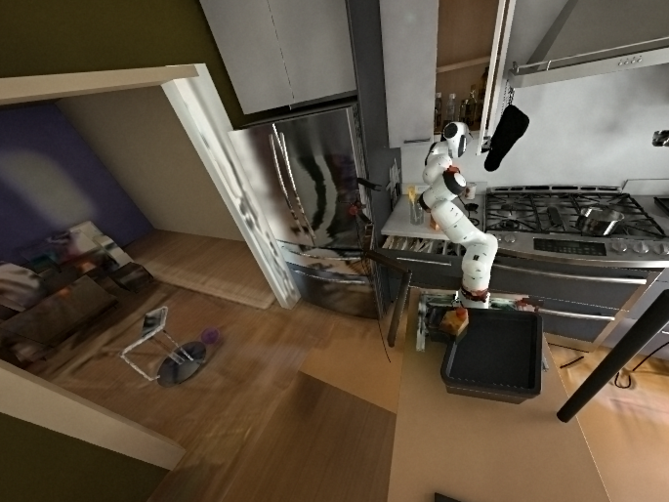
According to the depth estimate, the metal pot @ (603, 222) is 1.11 m from the camera.
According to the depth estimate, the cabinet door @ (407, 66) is 1.34 m from the camera.
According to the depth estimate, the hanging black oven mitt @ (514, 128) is 1.24 m from the camera.
